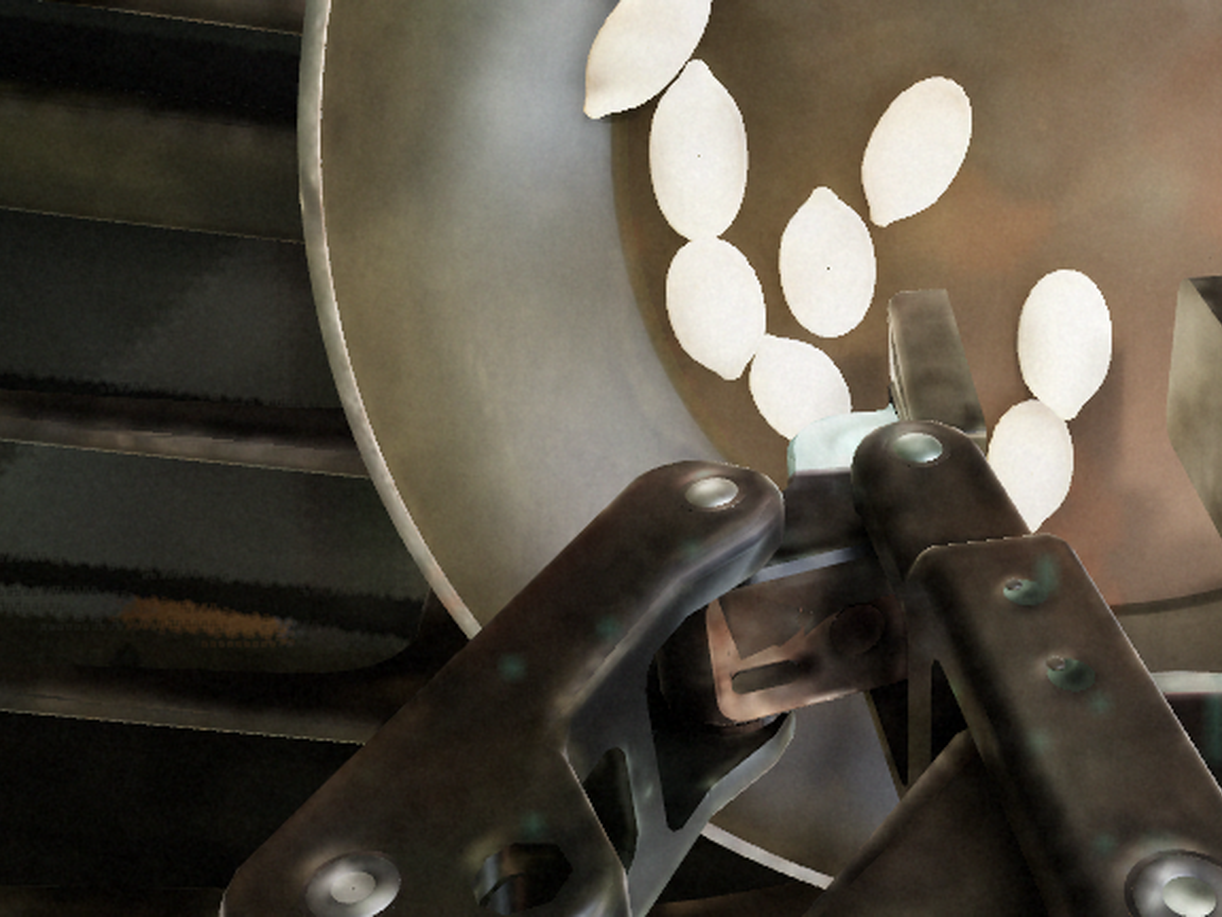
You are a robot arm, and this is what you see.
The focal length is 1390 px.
Query: How far does the pumpkin seed at (1059, 342) extend at its longest?
Options: 0.033 meters | 0.022 meters
Result: 0.022 meters
Query: Set the gripper width for the pumpkin seed at (1059, 342): how wide is it?
Result: 0.013 meters.
